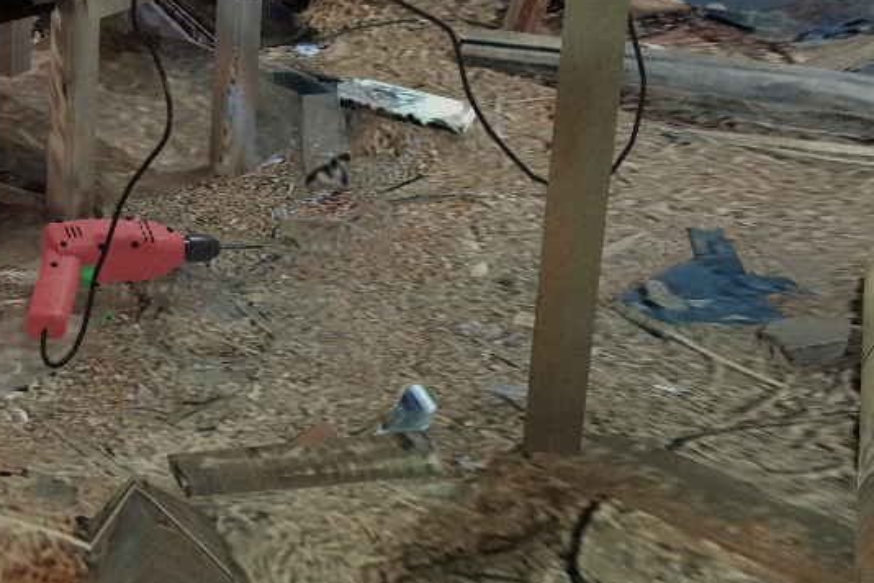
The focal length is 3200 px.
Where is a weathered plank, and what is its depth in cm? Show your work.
Pixel: (334, 457)
Opposite edges: (173, 475), (438, 452)
Apparent size = sqrt((438 - 173)^2 + (475 - 452)^2) = 266 px
Real size: about 27.1 cm
Distance from the camera = focal length * real size / apparent size = 3200 * 27.1 / 266 = 326.0 cm
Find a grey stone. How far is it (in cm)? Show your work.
Pixel: (825, 343)
Opposite edges: (759, 348), (849, 331)
Apparent size = sqrt((849 - 759)^2 + (348 - 331)^2) = 92 px
Real size: about 10.3 cm
Distance from the camera = focal length * real size / apparent size = 3200 * 10.3 / 92 = 358.3 cm
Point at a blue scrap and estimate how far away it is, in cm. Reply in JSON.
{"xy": [681, 290], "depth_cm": 374.0}
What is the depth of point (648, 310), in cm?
368.8
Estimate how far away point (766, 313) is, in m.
3.681
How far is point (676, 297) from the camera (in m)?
3.721
